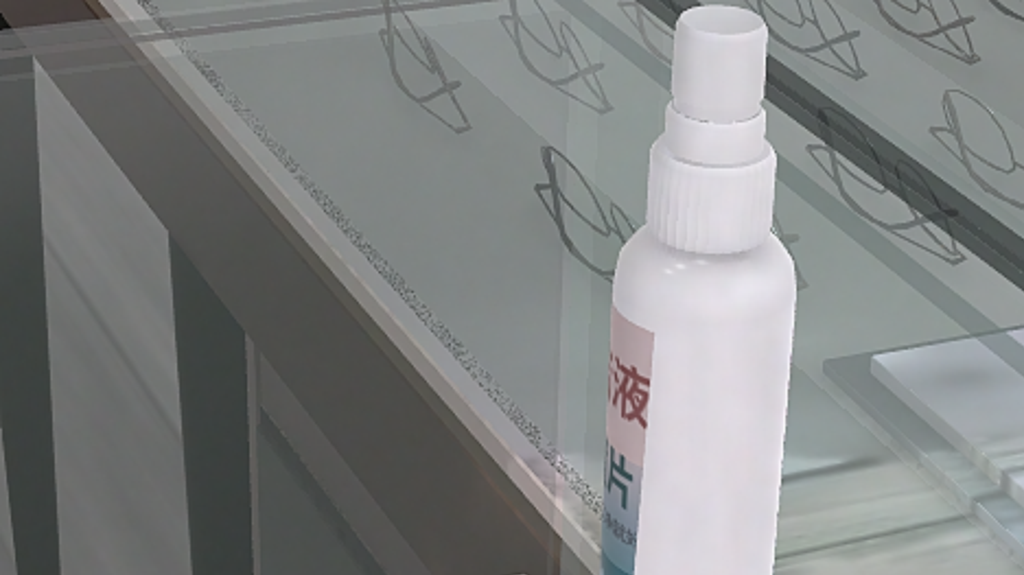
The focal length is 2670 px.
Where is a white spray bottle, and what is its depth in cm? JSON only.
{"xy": [694, 569], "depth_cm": 46.5}
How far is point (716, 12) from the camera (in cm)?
43.4
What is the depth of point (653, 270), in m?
0.44
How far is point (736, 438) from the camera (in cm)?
45.3
